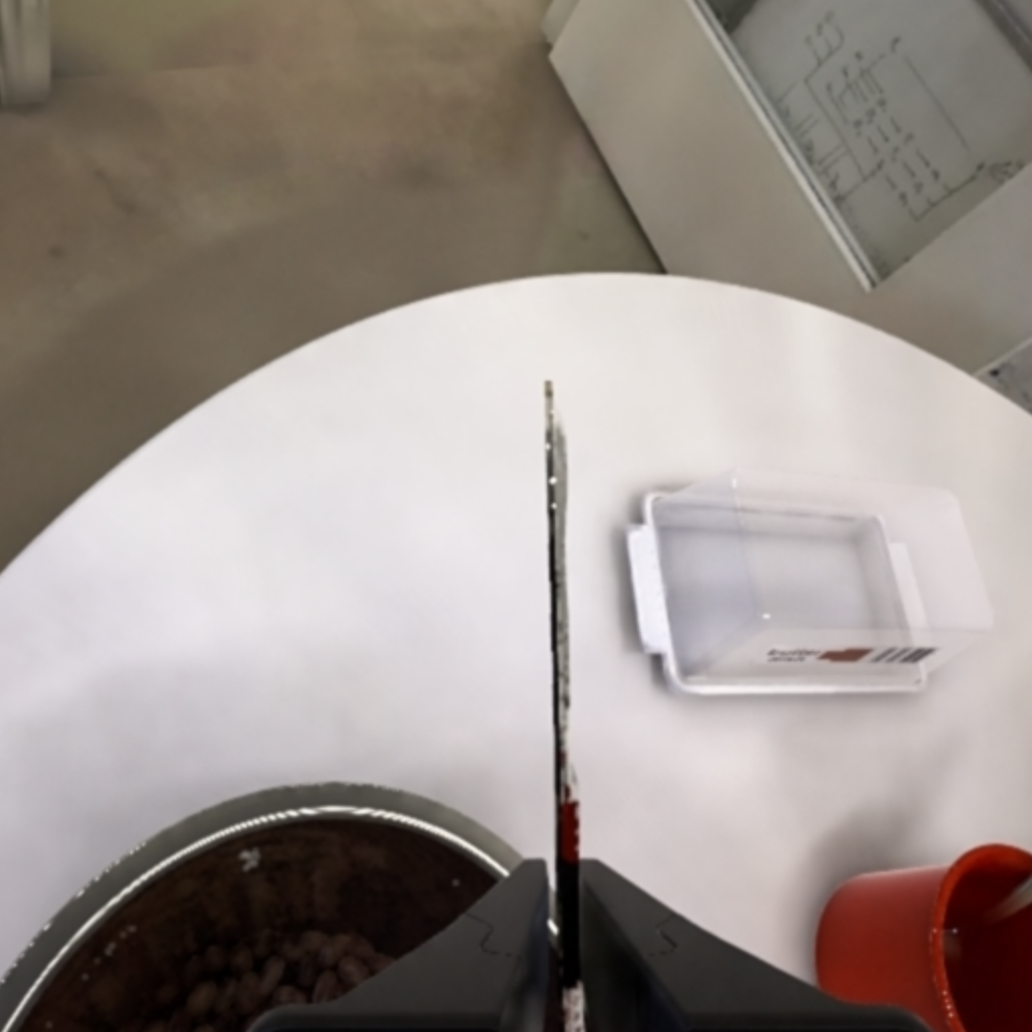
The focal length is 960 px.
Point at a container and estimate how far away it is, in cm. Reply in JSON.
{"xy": [902, 606], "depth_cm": 43.1}
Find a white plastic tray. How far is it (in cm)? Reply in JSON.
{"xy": [660, 626], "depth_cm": 44.7}
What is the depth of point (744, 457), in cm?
54.2
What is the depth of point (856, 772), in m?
0.474
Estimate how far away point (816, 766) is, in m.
0.467
